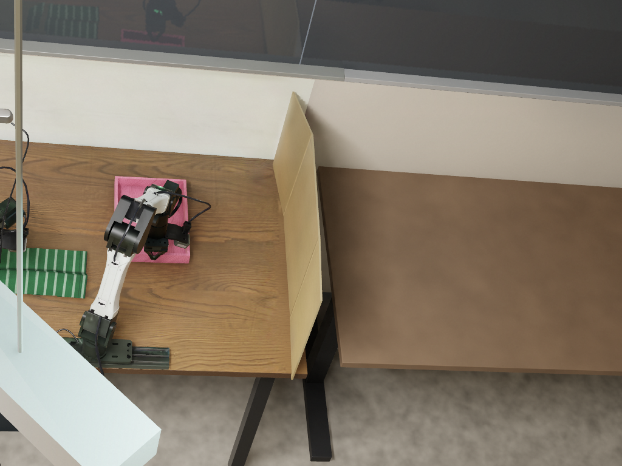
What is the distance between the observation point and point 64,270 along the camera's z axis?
3.042 m

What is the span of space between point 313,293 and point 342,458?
3.507ft

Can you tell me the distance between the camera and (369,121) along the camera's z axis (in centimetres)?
338.5

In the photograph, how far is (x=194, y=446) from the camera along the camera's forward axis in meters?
3.614

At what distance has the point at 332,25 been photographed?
3101mm

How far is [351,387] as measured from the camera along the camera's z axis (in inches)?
153.03

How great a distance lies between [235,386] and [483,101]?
1.329 metres

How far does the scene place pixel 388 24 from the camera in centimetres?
311.6

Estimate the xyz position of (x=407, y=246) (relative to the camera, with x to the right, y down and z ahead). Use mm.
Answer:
(307, 41, 3379)

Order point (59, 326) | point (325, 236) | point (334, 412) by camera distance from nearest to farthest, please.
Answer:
point (59, 326)
point (325, 236)
point (334, 412)

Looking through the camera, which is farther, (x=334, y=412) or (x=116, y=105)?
(x=334, y=412)

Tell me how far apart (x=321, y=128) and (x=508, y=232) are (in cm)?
70.6

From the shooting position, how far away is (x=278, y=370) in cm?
299.7

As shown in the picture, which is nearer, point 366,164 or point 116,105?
point 116,105

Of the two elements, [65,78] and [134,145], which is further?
[134,145]

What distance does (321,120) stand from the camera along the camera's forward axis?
11.036ft

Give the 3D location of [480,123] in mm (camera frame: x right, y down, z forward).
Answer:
(547, -354, 3441)

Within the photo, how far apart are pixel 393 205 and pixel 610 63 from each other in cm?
81.2

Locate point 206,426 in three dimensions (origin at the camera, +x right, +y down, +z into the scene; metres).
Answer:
(-0.360, 0.665, 3.670)

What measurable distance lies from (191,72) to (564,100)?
118.1cm

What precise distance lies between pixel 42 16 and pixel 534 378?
89.35 inches

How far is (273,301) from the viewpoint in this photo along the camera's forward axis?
313.9 cm

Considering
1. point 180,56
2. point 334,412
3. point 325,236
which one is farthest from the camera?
point 334,412
